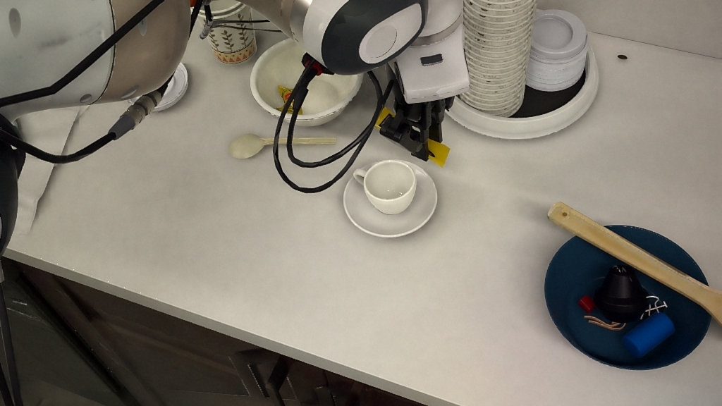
**I'm wondering how far the yellow packet at pixel x=441, y=156 is from the cream plastic spoon at pixel x=249, y=144. [cm] Digits only.**
28.0

**Out of the white round tray at pixel x=553, y=116 and the wooden spoon at pixel x=589, y=233, which is closer in?**
wooden spoon

**If I'm looking through this camera, how far away is the cream plastic spoon at pixel x=249, y=144 (cm)? Digits only.**
111.1

**how far away is point x=417, y=257 from the wooden spoon at pixel x=589, y=233
[cm] Digits only.**
20.8

**Kindly provide the distance between the plastic lid at pixel x=554, y=39 and the small white cup at pixel x=383, y=187. [cm] Digits only.**
30.5

**Depth reading at the yellow packet at pixel x=441, y=156 (cm)? Digits only.**
97.7

**At what distance from the camera does the small white cup at pixel x=383, y=187 appear (cm)? Digits only.**
104.0

